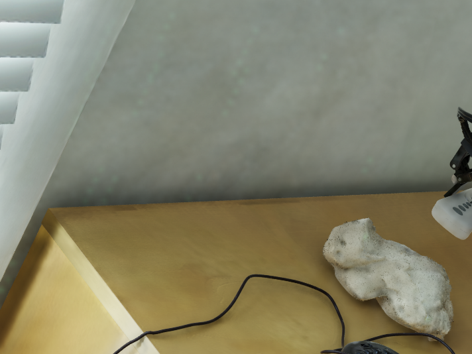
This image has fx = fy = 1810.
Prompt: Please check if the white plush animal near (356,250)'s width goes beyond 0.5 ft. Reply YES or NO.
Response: NO

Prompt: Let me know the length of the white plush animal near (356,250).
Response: about 0.6 ft

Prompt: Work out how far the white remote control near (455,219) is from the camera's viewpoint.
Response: about 7.8 ft

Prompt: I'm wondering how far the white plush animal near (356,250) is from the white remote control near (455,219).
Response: about 0.6 ft

